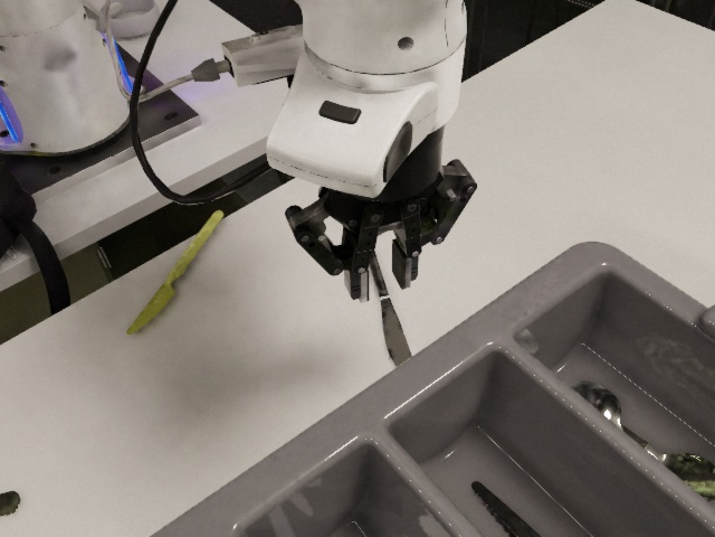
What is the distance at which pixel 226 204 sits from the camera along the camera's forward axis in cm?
127.0

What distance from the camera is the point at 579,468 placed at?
54.7 centimetres

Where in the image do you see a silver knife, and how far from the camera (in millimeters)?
[401,355], 686 millimeters

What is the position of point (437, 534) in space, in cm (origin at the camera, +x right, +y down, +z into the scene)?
(5.2, 17.4, 49.1)

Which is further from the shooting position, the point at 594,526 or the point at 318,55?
the point at 594,526

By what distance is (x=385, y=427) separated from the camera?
0.525m

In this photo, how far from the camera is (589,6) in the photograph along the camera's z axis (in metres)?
1.673

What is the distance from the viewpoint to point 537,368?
1.795 feet

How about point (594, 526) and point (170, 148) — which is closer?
point (594, 526)

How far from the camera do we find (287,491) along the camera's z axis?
496mm

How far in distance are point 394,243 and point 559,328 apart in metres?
0.167

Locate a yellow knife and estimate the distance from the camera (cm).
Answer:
[202,235], 80.7 cm

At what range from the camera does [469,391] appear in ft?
1.899

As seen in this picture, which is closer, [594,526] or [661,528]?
[661,528]

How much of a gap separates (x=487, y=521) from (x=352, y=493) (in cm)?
10.7

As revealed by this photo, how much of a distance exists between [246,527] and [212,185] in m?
0.899

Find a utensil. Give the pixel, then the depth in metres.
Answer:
(516, 523), 0.561 metres

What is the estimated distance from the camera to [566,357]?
66.0cm

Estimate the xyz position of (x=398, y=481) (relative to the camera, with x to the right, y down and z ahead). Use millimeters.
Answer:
(28, 144, 507)

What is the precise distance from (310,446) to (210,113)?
0.558 metres
